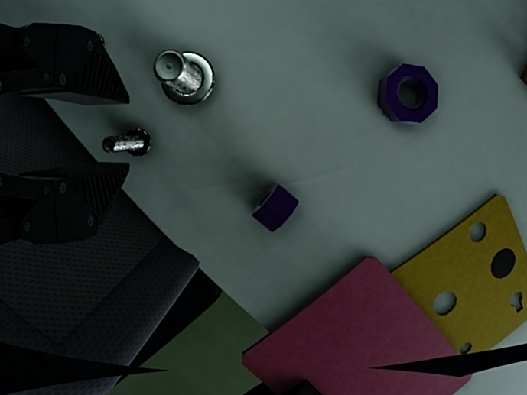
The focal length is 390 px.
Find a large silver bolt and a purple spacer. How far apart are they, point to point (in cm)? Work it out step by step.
Large silver bolt: pixel (190, 76), depth: about 22.2 cm
Purple spacer: pixel (271, 202), depth: about 24.4 cm
Offset in the image plane: about 9.1 cm
Depth offset = 24.4 - 22.2 = 2.2 cm
Distance = sqrt(offset in the image plane^2 + depth offset^2) = sqrt(9.1^2 + 2.2^2) = 9.4 cm
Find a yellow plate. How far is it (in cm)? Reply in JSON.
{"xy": [469, 264], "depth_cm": 25.9}
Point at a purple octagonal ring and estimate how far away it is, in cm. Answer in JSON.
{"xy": [426, 82], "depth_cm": 24.3}
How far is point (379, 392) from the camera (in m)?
0.260
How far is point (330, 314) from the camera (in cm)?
26.1
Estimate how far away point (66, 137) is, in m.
0.315
